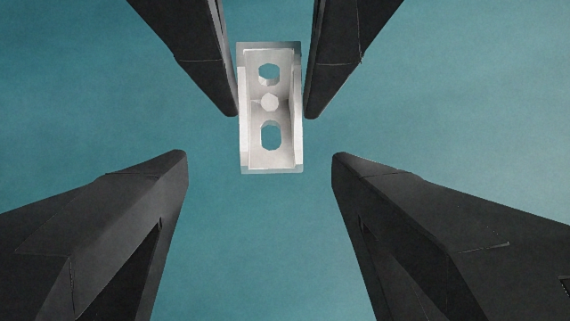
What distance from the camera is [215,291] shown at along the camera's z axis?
0.833ft

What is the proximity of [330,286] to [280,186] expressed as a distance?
0.161 ft

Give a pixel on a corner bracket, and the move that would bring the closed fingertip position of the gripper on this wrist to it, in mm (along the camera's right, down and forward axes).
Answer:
(282, 94), offset (6, -23, 38)

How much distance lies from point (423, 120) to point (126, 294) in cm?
20.1

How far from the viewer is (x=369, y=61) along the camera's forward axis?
31.8cm

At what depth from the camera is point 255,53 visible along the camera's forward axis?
184mm

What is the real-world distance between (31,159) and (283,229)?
0.11 meters

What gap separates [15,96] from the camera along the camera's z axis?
29.5 cm

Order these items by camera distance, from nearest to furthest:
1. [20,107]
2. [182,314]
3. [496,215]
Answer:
[496,215] → [182,314] → [20,107]

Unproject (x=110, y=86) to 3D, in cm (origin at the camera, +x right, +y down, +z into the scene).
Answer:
(-8.1, -3.5, 30.2)

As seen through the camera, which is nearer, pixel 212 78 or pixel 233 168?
pixel 212 78

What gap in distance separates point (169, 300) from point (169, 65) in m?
0.12

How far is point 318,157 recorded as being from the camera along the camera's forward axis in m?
0.29

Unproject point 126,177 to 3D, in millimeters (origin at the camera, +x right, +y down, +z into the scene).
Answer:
(-33, 4, 134)

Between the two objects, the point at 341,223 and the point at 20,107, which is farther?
the point at 20,107

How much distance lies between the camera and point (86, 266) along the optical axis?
0.10 meters

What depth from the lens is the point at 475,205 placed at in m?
0.11

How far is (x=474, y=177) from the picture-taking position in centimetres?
28.7
